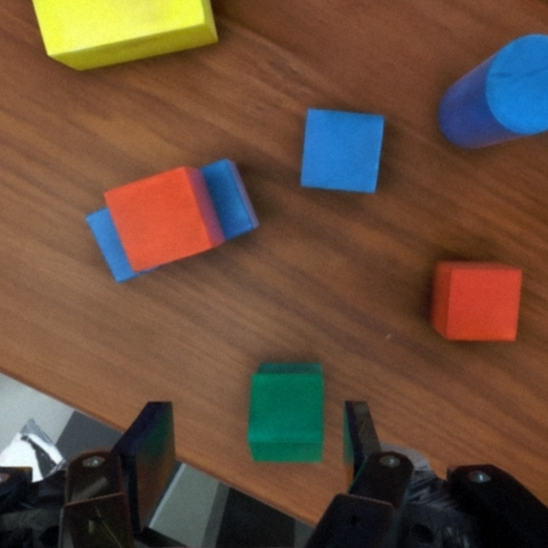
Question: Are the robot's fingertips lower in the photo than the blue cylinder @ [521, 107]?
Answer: yes

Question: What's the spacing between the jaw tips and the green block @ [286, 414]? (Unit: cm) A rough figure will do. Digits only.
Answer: 4

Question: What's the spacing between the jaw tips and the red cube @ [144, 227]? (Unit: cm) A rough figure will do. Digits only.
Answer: 8

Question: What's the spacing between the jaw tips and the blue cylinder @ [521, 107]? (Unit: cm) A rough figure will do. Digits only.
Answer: 13

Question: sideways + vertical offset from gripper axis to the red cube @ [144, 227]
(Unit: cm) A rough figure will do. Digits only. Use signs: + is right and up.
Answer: (-4, 6)

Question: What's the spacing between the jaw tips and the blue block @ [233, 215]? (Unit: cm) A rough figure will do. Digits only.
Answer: 8

